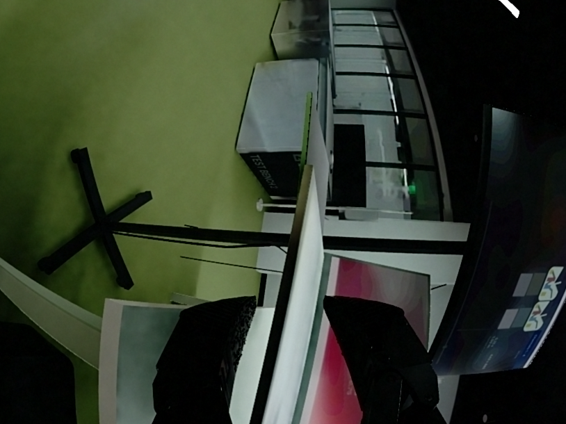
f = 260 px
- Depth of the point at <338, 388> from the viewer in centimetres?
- ~37.3 centimetres
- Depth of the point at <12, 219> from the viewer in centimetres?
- ~48.3 centimetres
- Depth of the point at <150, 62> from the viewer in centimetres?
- ~103.7 centimetres
